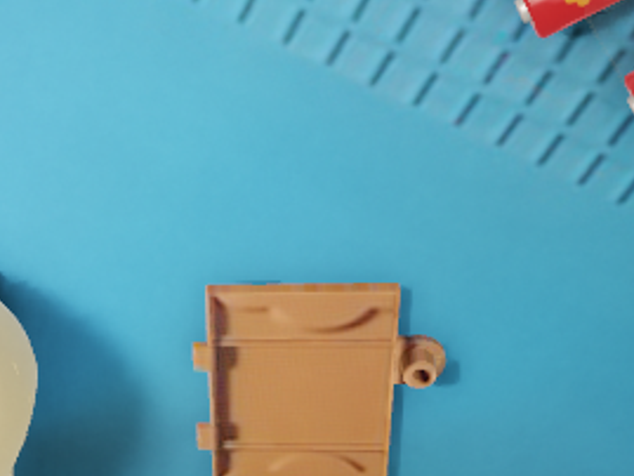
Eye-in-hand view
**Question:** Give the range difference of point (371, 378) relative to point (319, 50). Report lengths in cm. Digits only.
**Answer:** 3.0

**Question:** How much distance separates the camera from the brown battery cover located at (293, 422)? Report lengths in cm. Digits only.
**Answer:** 21.9

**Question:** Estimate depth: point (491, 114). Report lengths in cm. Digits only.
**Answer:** 19.1

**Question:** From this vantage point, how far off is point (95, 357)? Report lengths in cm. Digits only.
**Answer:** 21.2

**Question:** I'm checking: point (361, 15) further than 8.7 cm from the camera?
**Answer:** yes

